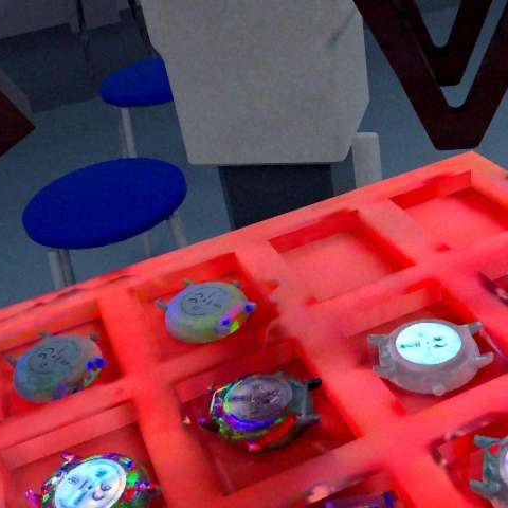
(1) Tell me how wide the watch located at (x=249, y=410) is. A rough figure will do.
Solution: about 5 cm
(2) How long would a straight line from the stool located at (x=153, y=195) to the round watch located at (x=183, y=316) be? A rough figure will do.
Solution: about 104 cm
